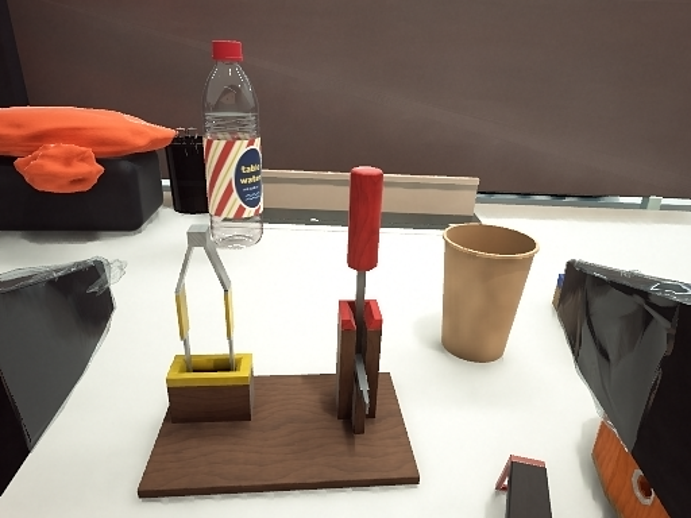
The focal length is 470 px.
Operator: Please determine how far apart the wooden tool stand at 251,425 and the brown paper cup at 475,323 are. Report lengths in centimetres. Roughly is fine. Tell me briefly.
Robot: ~18 cm
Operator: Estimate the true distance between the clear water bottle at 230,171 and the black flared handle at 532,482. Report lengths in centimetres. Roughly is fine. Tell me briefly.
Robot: Roughly 42 cm in a straight line.
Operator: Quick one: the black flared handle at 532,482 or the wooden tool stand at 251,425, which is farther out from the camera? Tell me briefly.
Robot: I'd go with the wooden tool stand.
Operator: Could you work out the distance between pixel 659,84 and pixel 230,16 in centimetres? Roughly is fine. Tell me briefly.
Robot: Around 67 cm, point to point.
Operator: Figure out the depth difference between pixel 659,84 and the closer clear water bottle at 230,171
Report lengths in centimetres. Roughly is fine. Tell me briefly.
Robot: It's 21 cm deeper.
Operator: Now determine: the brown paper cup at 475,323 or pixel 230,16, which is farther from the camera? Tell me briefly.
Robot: Pixel 230,16 sits farther back.
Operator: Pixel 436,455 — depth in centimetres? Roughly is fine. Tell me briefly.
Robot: The camera is 28 cm from pixel 436,455.
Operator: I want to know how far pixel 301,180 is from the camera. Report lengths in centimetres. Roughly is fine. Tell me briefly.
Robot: Around 72 cm.
